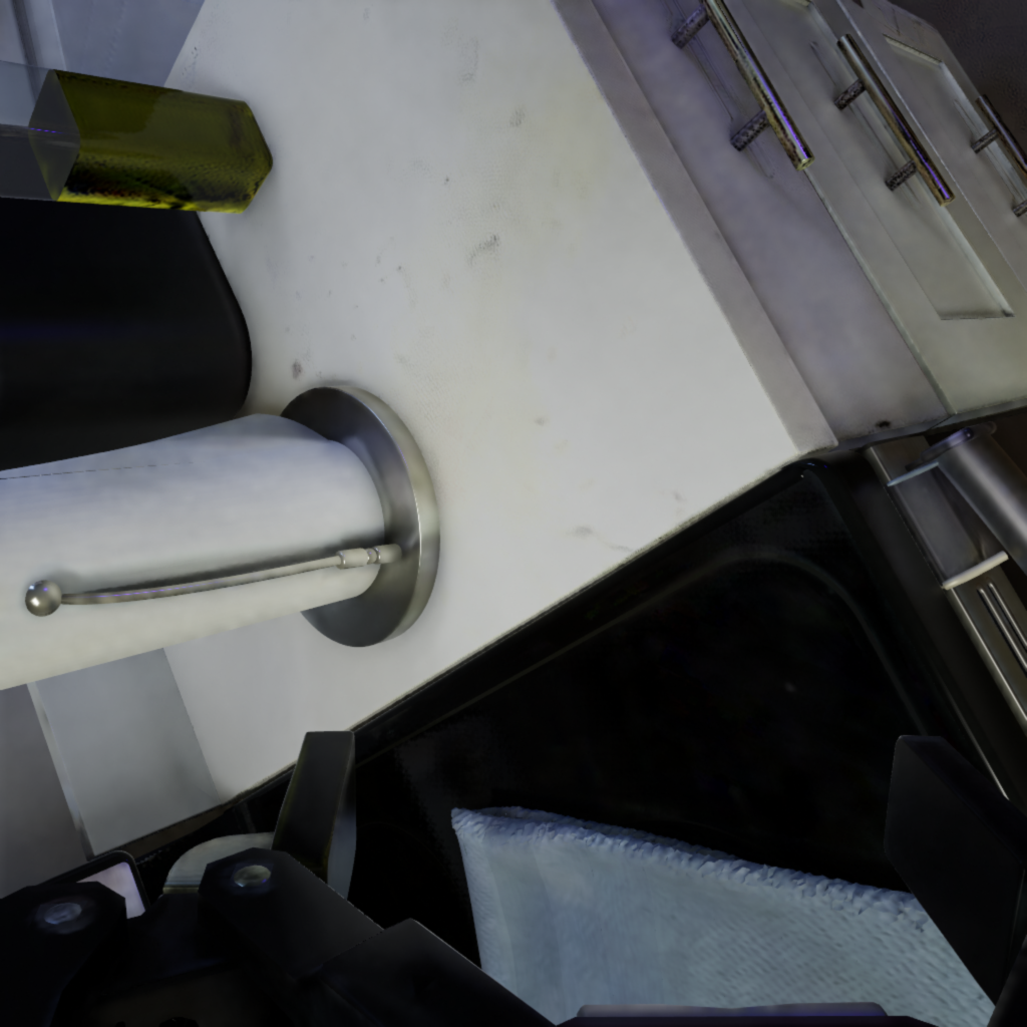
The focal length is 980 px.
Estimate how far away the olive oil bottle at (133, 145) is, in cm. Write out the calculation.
Physical size ≈ 7.3 cm
Edges: (129, 206), (138, 83)
Size in the image = √((138 - 129)² + (206 - 83)²) = 123 px
Distance = focal length × physical size / size in the image = 980 × 7.3 / 123 = 58.2 cm
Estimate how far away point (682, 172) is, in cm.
47.4
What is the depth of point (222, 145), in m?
0.615
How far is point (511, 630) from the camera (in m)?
0.567
